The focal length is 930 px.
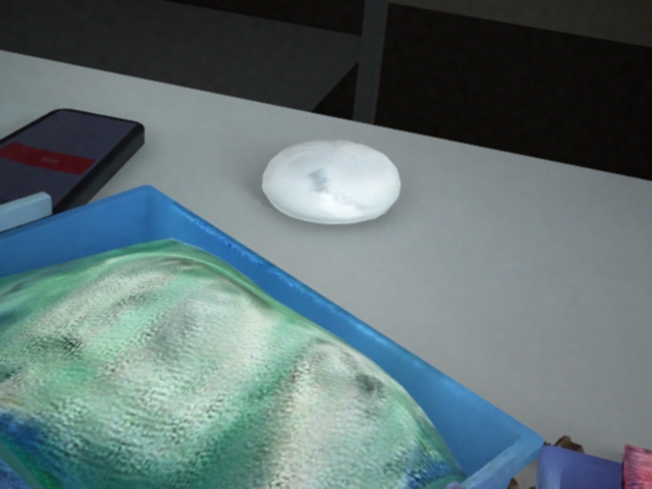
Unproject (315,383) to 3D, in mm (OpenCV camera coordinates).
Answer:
(-2, 29, 194)

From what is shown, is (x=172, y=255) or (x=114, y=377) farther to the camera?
(x=172, y=255)

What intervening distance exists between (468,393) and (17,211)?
4.99 inches

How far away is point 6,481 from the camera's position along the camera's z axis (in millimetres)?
171

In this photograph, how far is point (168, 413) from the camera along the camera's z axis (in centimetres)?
19.0

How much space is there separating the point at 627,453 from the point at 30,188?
0.259 m

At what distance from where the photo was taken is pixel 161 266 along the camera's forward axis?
0.228m

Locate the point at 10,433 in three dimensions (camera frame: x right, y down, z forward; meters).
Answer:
(-0.062, 0.037, 0.183)

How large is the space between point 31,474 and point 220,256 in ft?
0.297

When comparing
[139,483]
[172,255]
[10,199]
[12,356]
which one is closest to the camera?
[139,483]

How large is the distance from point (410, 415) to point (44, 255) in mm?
118

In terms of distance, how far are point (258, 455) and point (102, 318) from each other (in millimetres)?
55

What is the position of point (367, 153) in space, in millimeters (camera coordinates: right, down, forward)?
(17, -38, 388)

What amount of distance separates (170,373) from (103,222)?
0.082 meters

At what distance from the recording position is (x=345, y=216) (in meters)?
0.376

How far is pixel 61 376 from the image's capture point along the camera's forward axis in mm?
196

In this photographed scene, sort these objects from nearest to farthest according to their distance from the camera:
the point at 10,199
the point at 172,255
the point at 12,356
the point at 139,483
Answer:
the point at 139,483
the point at 12,356
the point at 172,255
the point at 10,199

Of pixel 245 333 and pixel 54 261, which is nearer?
pixel 245 333

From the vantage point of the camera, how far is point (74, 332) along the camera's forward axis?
0.683 ft

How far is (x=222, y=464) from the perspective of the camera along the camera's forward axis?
179 mm

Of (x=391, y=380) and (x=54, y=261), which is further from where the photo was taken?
(x=54, y=261)

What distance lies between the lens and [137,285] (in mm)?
221

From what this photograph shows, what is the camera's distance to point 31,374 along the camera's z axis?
0.197 meters
